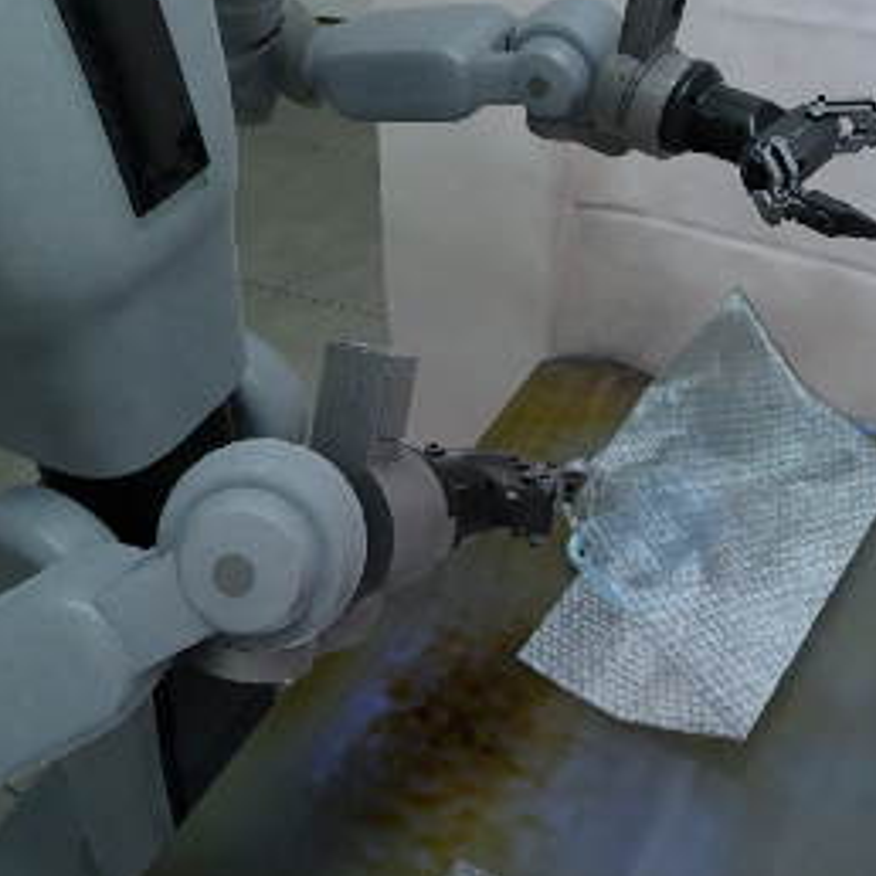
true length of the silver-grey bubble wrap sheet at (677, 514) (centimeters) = 32.0
